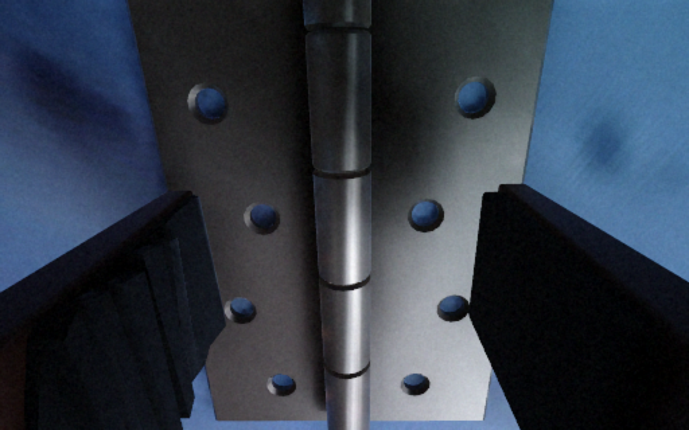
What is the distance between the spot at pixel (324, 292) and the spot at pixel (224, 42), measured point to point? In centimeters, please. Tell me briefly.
5.3 centimetres

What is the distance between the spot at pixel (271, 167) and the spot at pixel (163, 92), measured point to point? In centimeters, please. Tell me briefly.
2.5 centimetres

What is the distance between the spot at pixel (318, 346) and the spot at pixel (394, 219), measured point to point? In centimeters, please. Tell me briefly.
4.0 centimetres

